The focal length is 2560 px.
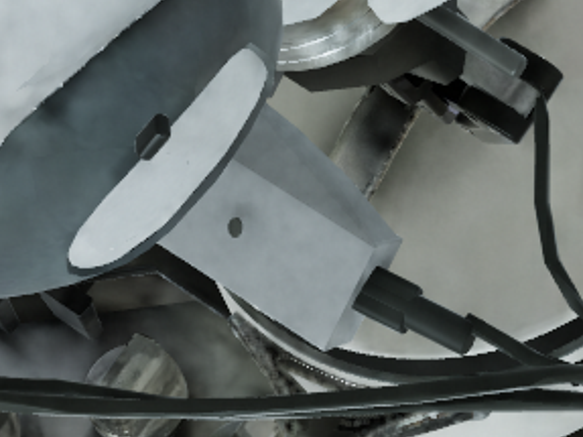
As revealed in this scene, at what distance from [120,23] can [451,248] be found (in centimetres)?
32.0

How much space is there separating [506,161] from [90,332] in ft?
0.827

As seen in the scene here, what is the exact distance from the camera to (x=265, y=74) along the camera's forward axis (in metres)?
0.652

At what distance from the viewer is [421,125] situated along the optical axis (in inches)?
36.66

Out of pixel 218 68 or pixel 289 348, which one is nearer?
pixel 218 68

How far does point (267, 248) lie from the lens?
0.735 m

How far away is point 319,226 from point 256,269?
0.024 metres

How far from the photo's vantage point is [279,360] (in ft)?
3.076

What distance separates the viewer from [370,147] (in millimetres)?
907

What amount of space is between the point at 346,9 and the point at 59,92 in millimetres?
121

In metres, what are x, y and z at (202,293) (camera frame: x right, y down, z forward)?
(-0.037, 0.031, 1.063)

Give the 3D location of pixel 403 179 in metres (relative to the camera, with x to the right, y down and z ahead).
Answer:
(0.040, -0.014, 0.923)

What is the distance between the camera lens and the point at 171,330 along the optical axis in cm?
110.7

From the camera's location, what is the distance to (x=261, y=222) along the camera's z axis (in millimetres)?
735

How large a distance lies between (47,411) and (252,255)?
0.629 feet

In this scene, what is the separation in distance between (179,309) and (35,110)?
507mm

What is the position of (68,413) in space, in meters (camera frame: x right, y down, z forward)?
(-0.048, 0.042, 0.551)

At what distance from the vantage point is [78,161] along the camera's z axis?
0.613m

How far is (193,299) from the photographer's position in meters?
1.111
